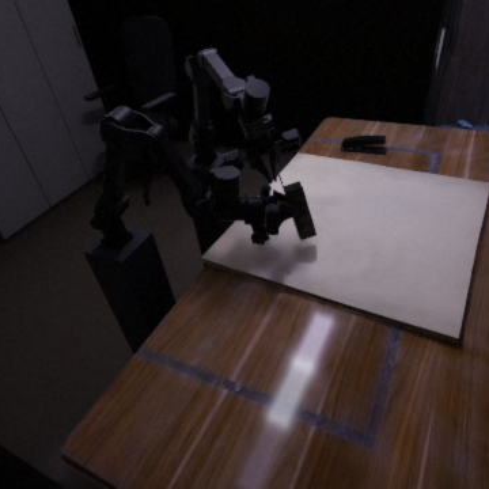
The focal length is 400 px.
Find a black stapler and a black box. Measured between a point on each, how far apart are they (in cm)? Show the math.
Black stapler: at (361, 146), depth ≈ 141.2 cm
Black box: at (292, 189), depth ≈ 95.9 cm
Offset in the image plane ≈ 36.3 cm
Depth offset = 141.2 - 95.9 = 45.3 cm
Total distance = √(offset in the image plane² + depth offset²) = √(36.3² + 45.3²) = 58.0 cm
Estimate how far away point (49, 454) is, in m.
1.557
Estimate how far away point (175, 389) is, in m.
0.754
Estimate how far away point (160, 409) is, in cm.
72.5
